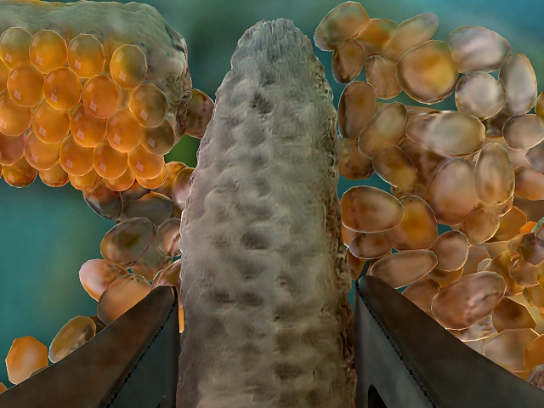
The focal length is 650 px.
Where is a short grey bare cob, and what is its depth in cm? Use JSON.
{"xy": [252, 218], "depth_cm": 9.6}
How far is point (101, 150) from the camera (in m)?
0.102
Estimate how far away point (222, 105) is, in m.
0.103
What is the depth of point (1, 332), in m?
0.122
